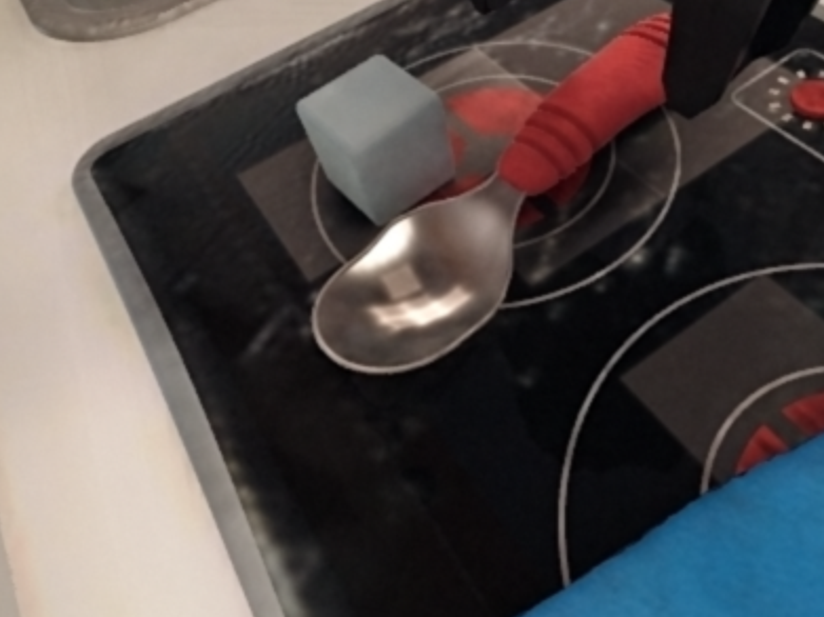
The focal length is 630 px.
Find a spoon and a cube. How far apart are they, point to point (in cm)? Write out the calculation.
Spoon: pixel (378, 302), depth: about 13.2 cm
Cube: pixel (395, 167), depth: about 13.7 cm
Difference in the image plane: about 2.9 cm
Depth difference = 13.7 - 13.2 = 0.5 cm
Total distance = sqrt(difference in the image plane^2 + depth difference^2) = sqrt(2.9^2 + 0.5^2) = 2.9 cm
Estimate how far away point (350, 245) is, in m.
0.147
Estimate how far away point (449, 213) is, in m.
0.139
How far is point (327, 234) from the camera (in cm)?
14.9
